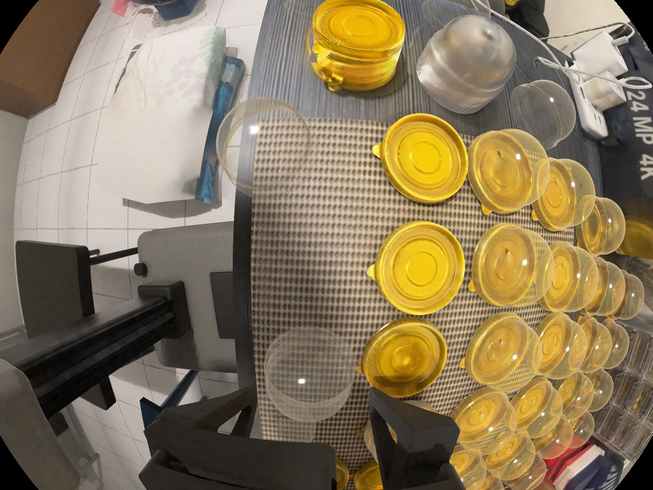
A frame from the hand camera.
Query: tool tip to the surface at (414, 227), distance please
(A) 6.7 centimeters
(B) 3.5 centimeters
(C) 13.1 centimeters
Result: (C) 13.1 centimeters
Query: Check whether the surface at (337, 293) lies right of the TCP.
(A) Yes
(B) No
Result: (A) Yes
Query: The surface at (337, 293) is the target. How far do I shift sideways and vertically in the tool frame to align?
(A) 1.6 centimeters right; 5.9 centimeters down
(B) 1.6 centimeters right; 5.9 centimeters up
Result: (B) 1.6 centimeters right; 5.9 centimeters up
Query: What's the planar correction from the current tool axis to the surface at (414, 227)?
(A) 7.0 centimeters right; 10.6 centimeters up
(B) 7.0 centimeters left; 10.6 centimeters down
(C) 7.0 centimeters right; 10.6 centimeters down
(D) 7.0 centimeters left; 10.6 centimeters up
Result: (A) 7.0 centimeters right; 10.6 centimeters up
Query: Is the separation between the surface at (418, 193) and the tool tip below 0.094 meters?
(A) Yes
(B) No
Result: (B) No
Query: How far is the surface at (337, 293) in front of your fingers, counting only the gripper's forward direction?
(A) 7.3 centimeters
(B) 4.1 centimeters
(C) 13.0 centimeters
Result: (B) 4.1 centimeters
